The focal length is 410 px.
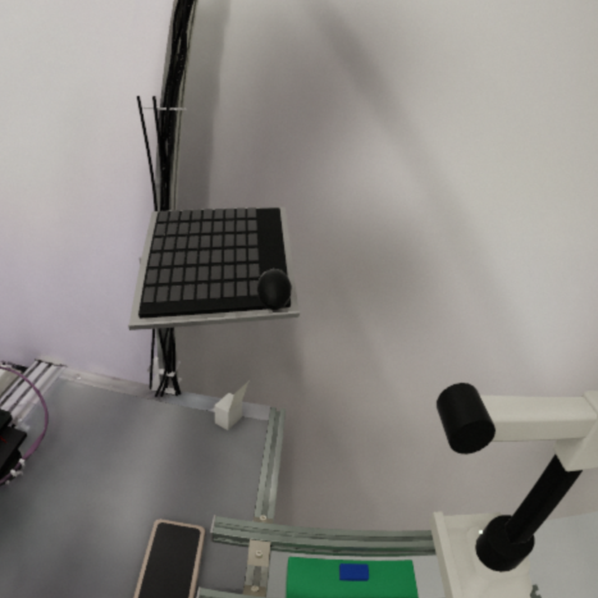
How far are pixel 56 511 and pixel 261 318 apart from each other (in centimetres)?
42.8

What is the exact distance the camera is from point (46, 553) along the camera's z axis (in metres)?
0.40

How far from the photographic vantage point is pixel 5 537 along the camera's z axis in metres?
0.40

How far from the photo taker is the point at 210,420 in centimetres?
71.0

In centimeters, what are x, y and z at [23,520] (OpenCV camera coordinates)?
(-40.2, 32.5, 43.7)

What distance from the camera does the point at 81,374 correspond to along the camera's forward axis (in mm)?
756

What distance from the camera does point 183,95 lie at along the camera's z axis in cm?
53.5

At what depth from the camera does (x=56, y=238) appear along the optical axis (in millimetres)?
662

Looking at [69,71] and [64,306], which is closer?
[69,71]

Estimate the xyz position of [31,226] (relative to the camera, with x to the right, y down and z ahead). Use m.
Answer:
(-0.513, -0.132, 0.652)

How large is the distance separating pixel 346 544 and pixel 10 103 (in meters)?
0.90

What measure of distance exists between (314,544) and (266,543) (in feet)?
0.21

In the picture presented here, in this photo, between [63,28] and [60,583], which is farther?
[63,28]

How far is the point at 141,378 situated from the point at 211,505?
342mm

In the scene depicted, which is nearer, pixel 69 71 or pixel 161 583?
pixel 161 583

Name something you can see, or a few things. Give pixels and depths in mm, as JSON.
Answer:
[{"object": "phone", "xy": [182, 548], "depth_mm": 460}]

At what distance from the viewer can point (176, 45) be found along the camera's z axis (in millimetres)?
482

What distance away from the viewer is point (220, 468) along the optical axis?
613 millimetres
